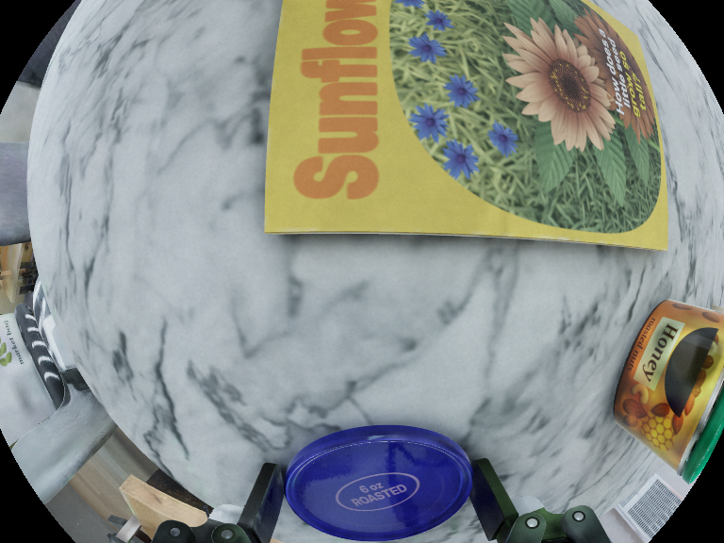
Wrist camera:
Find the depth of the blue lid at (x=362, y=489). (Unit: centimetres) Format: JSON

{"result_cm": 9.2}

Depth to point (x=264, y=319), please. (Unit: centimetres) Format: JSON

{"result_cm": 8.8}

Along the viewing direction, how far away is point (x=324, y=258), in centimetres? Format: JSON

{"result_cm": 8.6}

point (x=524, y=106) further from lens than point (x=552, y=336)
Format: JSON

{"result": false}

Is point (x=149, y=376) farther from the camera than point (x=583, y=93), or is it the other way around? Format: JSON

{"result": "point (x=149, y=376)"}

